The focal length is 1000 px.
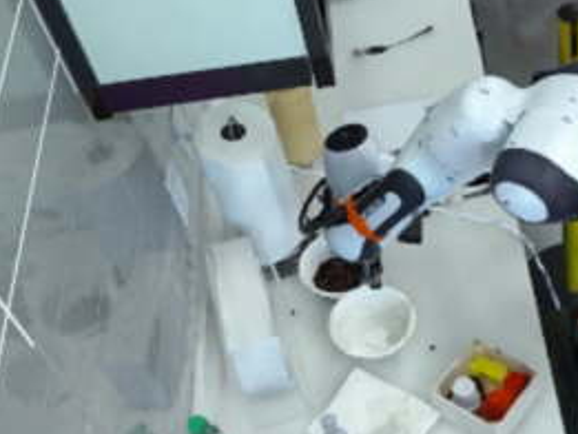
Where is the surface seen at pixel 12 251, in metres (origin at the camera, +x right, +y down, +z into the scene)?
(-0.287, 0.037, 1.076)

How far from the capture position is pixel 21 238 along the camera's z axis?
110.3 centimetres

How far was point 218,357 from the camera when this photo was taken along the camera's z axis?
181.9cm

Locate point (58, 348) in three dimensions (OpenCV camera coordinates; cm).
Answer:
(-25.8, 14.9, 115.2)

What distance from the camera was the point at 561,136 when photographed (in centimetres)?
110.2

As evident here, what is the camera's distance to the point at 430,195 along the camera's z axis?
1.306 meters

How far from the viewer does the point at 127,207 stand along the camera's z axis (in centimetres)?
148.8

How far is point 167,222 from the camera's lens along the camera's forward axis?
168.7 cm

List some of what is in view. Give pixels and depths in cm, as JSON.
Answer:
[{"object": "paper towel roll", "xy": [244, 189], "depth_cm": 174.9}, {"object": "wooden box", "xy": [457, 417], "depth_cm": 162.1}]

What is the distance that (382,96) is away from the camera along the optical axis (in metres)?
2.211

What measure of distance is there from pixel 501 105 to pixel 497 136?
1.45 inches

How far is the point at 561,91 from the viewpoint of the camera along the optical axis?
44.83 inches
